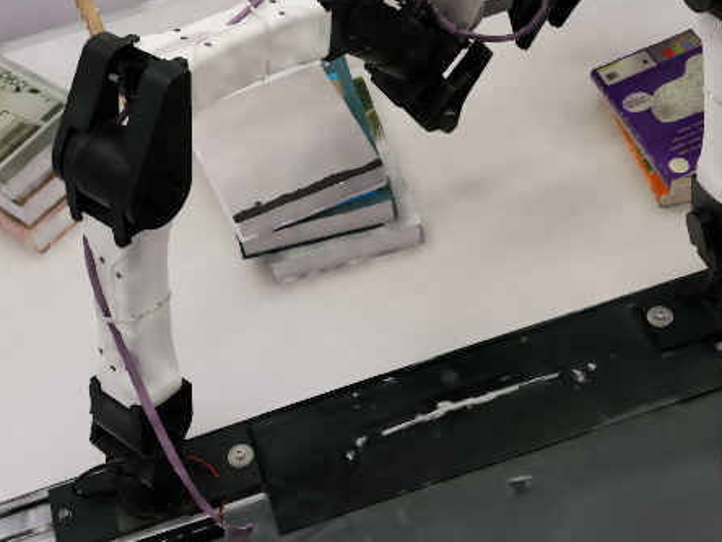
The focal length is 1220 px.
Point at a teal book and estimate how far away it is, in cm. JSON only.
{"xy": [373, 214], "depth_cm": 131.5}
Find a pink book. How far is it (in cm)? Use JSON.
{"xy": [52, 220], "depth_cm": 140.9}
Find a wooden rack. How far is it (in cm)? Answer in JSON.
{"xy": [88, 7], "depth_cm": 140.1}
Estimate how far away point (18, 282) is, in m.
1.391
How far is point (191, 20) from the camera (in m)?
1.661
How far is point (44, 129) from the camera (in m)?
1.383
